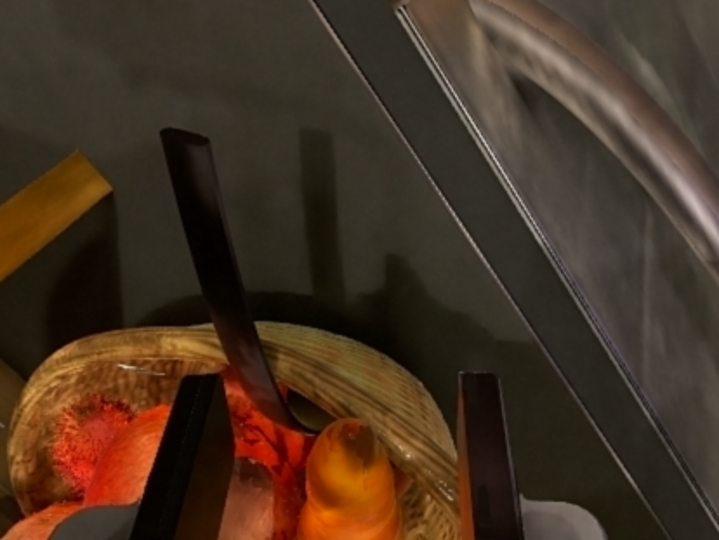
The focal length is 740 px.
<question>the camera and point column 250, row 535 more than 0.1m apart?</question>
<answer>Yes</answer>
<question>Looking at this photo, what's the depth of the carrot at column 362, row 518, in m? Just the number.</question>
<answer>0.203</answer>
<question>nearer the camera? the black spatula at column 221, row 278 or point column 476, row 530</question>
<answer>point column 476, row 530</answer>
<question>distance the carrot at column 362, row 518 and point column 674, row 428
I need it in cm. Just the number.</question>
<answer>18.3</answer>
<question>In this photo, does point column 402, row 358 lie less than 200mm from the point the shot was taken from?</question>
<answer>No</answer>
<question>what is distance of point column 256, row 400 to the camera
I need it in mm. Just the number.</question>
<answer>231</answer>
